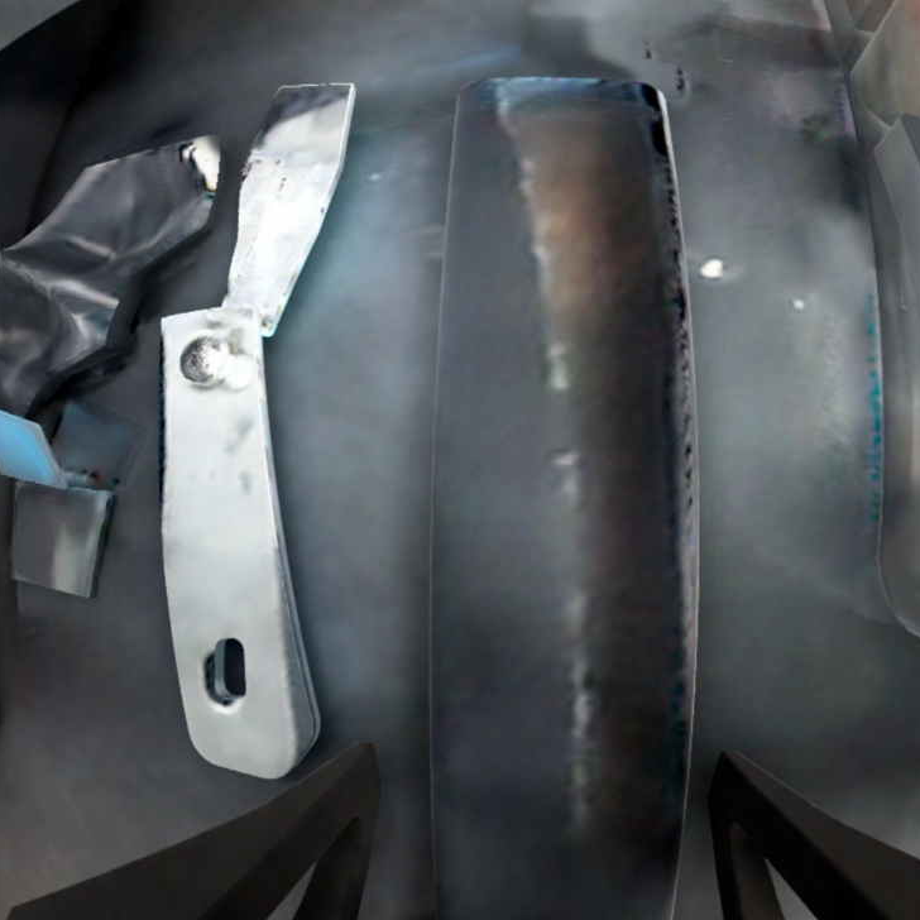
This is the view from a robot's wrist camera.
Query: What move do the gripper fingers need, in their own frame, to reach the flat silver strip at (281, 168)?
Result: 0.064 m left, 0.123 m up and 0.050 m forward
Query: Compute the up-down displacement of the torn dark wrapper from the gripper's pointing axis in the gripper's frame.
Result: 0.107 m up
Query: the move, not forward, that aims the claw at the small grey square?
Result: 0.119 m left and 0.041 m up
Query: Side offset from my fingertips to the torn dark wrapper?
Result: 0.116 m left
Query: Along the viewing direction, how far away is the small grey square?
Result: 0.117 m
